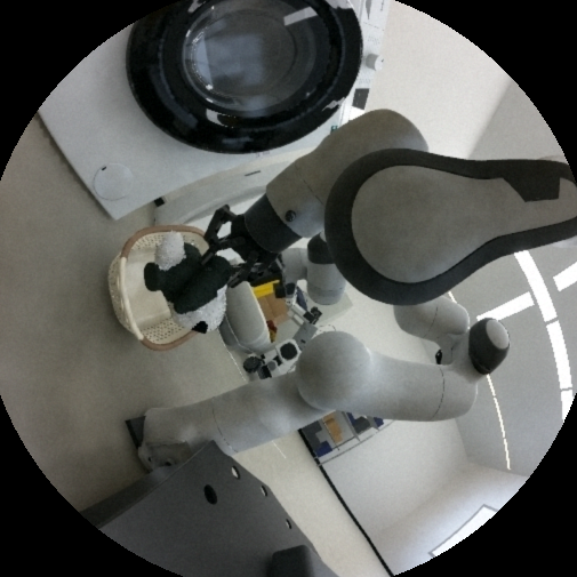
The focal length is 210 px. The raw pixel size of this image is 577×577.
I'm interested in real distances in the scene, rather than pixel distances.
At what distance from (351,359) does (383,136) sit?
0.795 feet

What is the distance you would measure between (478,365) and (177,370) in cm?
70.3

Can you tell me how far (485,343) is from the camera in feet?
0.821

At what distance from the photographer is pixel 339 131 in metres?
0.166

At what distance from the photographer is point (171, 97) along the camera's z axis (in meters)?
0.213

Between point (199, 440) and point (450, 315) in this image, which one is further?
point (450, 315)

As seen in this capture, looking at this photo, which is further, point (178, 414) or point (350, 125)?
point (178, 414)

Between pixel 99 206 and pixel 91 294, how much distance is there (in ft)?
0.840

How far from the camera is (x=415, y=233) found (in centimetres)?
8.8

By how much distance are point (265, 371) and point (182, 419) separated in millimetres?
1436

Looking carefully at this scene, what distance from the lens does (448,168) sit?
0.259 feet

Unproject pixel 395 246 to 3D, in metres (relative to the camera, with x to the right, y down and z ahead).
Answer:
(0.053, -0.021, 0.094)

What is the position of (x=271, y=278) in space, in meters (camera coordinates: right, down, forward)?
(-0.025, -0.015, 0.313)

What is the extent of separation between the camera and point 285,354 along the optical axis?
1.819 m

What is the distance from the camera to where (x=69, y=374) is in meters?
0.153

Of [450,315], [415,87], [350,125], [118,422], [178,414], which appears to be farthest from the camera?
[415,87]

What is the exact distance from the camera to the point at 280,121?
353 mm

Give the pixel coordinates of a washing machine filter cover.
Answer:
(109, 185)
